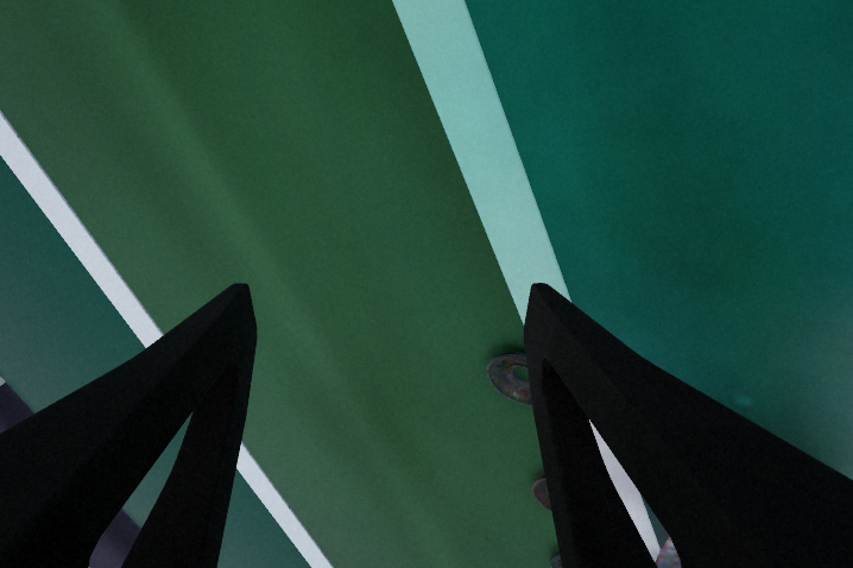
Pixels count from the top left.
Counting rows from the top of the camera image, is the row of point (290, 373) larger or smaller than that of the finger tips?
larger

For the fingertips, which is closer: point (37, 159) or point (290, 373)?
point (290, 373)

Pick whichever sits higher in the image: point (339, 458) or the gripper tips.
the gripper tips

